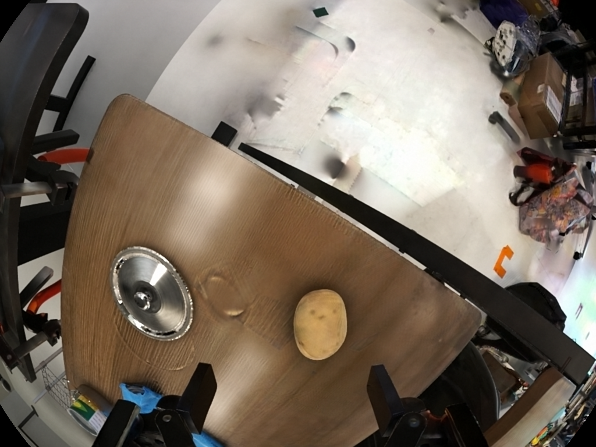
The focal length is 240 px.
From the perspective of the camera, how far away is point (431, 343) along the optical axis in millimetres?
196

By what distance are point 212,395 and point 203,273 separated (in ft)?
0.34

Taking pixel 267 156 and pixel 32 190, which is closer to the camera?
pixel 32 190

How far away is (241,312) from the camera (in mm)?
189

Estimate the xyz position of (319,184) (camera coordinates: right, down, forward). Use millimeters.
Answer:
(39, -71, 437)

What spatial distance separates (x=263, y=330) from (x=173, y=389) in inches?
6.22

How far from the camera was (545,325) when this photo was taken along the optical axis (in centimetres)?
12.7

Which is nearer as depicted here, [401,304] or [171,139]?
[171,139]

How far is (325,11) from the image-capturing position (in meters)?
0.73

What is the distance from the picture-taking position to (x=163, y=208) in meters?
0.18

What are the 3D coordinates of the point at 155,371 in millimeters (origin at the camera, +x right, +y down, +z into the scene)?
(-164, 170, 205)

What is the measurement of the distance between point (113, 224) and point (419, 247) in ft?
1.09

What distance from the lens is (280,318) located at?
0.19 m

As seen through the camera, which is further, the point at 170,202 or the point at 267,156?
the point at 267,156

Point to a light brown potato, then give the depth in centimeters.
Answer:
[318,341], 15.9 centimeters

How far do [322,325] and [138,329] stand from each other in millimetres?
187

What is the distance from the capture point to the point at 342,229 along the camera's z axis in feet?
0.58

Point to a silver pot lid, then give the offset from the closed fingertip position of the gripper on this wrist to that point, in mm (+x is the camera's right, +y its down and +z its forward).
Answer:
[162,289], offset (-117, -23, 60)

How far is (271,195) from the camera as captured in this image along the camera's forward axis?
0.17 metres
